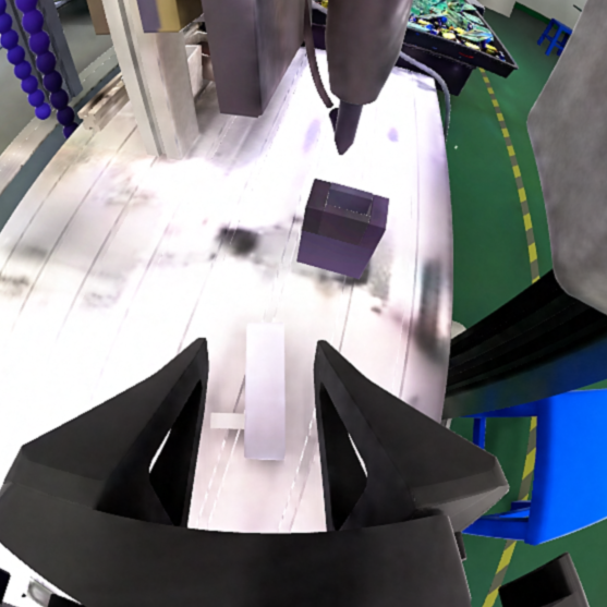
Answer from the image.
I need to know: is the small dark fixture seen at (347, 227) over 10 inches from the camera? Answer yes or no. no
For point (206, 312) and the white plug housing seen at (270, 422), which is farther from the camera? point (206, 312)
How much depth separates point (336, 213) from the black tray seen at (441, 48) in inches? 5.4
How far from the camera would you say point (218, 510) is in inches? 5.3
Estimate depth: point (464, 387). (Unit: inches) 17.2
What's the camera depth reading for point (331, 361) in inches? 3.8
